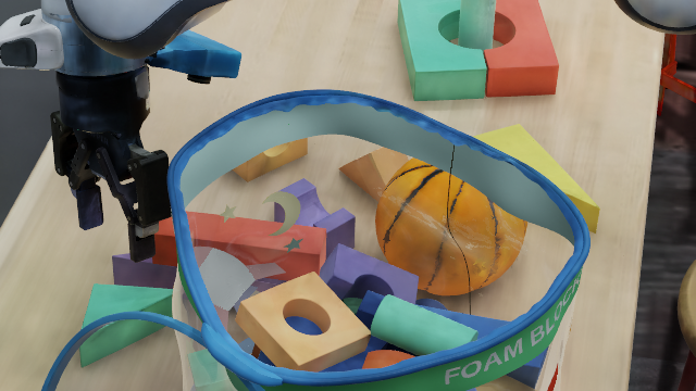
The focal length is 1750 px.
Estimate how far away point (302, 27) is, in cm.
193.7
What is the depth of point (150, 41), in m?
1.260
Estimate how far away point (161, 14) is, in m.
1.244
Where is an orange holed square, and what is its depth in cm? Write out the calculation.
Location: (339, 330)
Opposite edges: (268, 289), (337, 363)
Apparent size = √((337 - 268)² + (363 - 289)²) = 101 px
True size ≈ 7.9 cm
Distance = focal length · true size / apparent size = 1750 · 7.9 / 101 = 136.9 cm
